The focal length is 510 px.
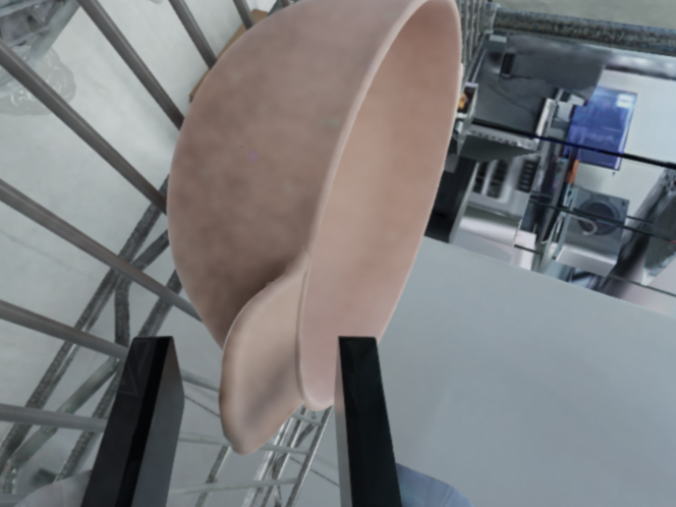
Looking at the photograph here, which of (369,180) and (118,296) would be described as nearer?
(118,296)

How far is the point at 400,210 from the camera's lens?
0.206 meters

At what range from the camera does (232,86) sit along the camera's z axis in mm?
106

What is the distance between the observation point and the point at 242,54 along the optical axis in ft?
0.361

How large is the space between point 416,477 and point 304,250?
0.040m

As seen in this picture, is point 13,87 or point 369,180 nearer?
point 369,180

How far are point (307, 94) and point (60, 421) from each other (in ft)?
0.342

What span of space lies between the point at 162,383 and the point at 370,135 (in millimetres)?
135

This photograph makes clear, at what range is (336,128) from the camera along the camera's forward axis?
0.092 m

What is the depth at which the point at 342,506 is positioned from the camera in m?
0.096

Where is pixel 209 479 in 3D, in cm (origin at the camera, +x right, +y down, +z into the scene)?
(-6.3, 10.4, 25.6)

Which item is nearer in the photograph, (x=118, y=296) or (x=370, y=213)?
(x=118, y=296)

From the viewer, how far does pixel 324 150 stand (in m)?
0.093

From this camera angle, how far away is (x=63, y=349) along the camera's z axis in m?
0.161

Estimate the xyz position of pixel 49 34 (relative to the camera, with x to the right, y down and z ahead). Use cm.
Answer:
(-33.9, -25.7, 53.0)

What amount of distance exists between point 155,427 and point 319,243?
12.3cm

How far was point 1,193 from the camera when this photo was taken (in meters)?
0.091
